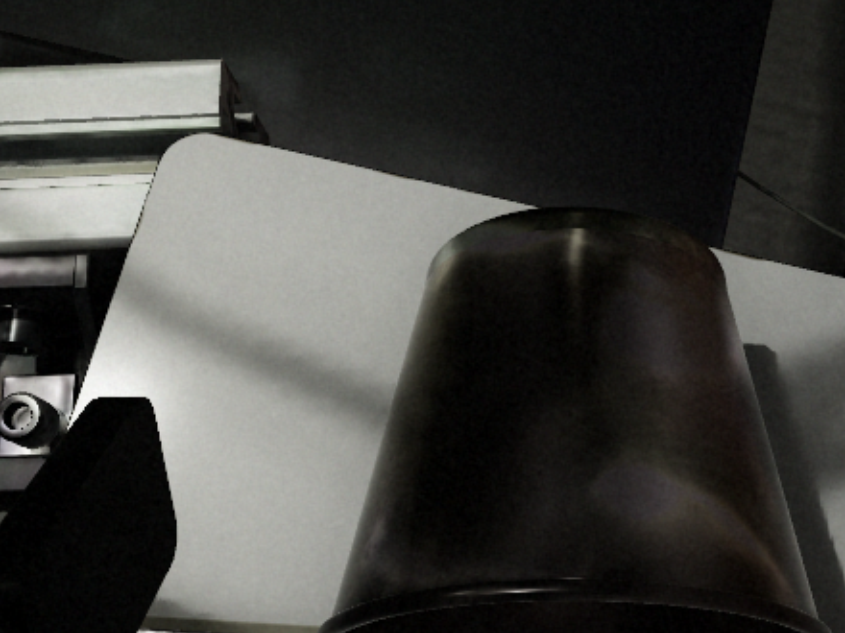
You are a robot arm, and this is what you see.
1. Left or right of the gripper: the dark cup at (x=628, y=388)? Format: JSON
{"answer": "right"}
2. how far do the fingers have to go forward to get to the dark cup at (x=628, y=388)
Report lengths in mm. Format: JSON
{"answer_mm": 10}
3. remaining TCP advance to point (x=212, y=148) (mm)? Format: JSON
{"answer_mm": 90}
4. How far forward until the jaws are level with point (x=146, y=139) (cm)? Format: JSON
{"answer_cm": 10.8}
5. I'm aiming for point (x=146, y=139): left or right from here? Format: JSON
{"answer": "left"}
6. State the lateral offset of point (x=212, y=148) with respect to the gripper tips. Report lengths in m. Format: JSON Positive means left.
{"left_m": 0.064}
